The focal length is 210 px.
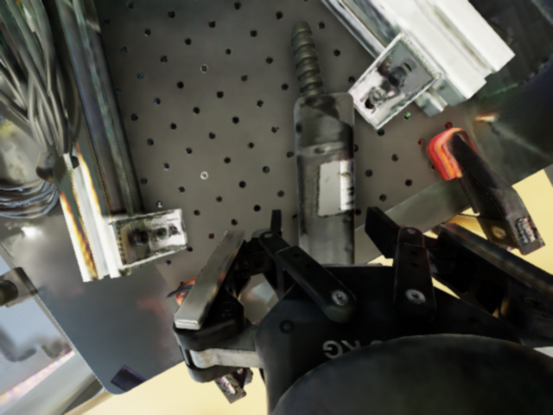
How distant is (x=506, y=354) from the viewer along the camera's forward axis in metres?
0.035

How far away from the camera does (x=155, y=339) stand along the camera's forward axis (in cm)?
22.4

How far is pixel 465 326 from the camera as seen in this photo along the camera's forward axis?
67 mm

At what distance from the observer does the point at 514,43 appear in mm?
180

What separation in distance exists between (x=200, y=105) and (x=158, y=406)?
46.0 cm

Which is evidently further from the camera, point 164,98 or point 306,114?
point 164,98

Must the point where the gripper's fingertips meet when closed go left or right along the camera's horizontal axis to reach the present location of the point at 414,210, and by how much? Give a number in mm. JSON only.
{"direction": "right", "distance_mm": 94}

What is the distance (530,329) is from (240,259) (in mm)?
114

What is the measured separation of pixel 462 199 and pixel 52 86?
1.120ft

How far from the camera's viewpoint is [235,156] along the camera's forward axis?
0.615 ft

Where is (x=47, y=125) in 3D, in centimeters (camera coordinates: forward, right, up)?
(14.8, -16.2, 5.8)

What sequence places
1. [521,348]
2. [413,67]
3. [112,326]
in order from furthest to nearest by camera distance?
[112,326] → [413,67] → [521,348]

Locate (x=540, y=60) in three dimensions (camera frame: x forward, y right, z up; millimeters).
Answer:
(181, 229, 127)

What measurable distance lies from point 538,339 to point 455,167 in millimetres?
139

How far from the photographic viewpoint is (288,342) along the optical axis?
0.065m

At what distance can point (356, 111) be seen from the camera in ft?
0.589

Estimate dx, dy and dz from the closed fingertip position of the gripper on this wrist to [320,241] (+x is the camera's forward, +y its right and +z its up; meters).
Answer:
(-0.008, -0.003, -0.019)

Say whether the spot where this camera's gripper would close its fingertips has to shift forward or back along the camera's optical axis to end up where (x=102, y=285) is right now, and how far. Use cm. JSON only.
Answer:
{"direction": "forward", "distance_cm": 4.8}

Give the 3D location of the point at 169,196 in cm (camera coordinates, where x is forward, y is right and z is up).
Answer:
(19.4, -9.9, 1.0)

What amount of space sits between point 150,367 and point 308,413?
0.902 feet

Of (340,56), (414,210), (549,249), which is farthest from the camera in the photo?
(549,249)

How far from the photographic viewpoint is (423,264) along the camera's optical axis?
0.281 ft

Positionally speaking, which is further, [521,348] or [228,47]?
[228,47]

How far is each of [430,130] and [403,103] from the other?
0.049 meters

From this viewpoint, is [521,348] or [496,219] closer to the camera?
[521,348]

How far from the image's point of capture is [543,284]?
0.074 meters

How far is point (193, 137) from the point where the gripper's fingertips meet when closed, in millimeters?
133
